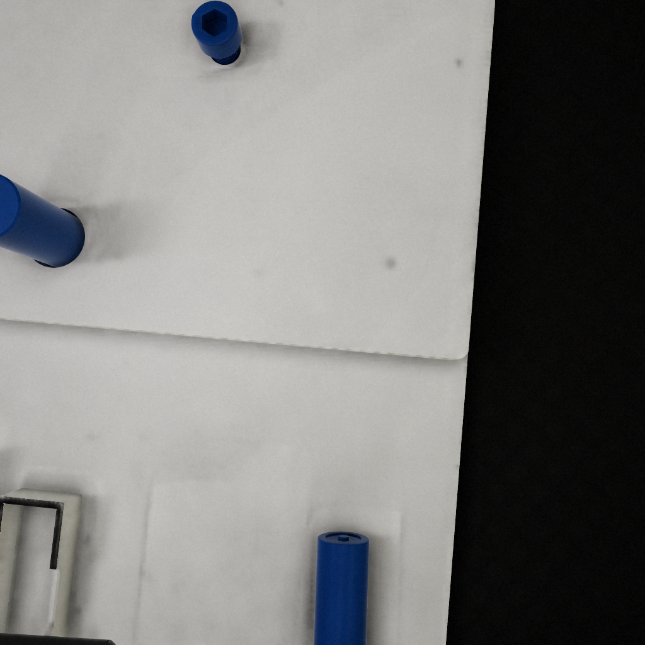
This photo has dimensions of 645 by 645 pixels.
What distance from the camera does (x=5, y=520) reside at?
0.607 ft

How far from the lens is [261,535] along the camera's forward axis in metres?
0.19

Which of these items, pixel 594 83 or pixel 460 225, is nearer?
pixel 460 225

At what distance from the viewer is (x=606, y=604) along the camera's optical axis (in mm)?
193

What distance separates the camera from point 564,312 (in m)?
0.20

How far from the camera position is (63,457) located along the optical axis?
196 mm

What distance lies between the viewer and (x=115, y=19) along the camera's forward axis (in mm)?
192

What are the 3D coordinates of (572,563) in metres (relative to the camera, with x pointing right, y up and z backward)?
(0.074, -0.071, -0.194)

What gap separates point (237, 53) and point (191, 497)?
0.13 metres

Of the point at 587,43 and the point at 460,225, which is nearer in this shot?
the point at 460,225

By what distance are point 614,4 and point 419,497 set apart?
16.5 centimetres

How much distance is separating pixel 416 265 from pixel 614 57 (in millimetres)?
96

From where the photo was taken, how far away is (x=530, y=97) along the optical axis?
205 millimetres

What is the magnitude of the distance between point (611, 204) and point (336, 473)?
11.7cm

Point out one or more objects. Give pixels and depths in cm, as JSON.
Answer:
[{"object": "small blue stepped cylinder", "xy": [206, 26], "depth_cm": 18.0}]

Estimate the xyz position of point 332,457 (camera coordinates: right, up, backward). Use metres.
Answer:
(0.003, -0.040, -0.193)

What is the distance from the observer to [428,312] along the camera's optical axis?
18.1 centimetres
